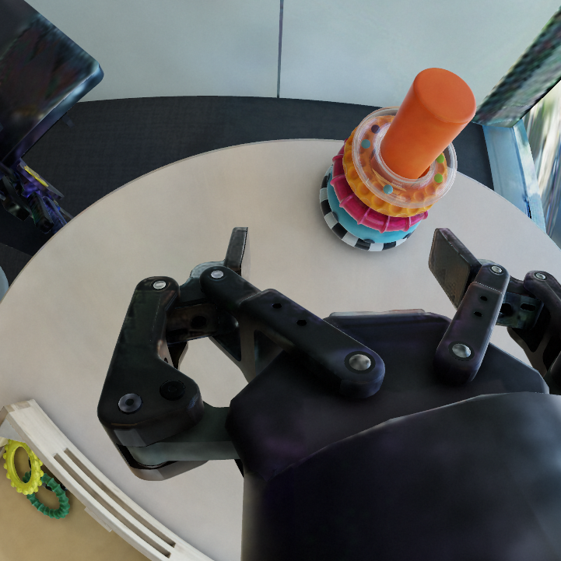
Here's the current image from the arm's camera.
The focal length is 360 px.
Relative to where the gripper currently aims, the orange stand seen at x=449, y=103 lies 6.4 cm to the right and 6.2 cm up.
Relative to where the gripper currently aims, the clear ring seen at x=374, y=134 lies 4.0 cm to the right and 3.0 cm up.
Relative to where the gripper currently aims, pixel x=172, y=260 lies 13.5 cm to the left and 9.9 cm down.
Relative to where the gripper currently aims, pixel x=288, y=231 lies 2.0 cm to the left and 8.0 cm down.
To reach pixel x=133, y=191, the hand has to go left.
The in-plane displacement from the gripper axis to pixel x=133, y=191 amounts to 18.5 cm to the left and 4.2 cm down.
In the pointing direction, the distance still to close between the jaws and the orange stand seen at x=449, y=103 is 3.3 cm.
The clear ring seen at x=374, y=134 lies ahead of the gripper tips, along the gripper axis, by 9.8 cm.
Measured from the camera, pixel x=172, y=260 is 34.4 cm away.
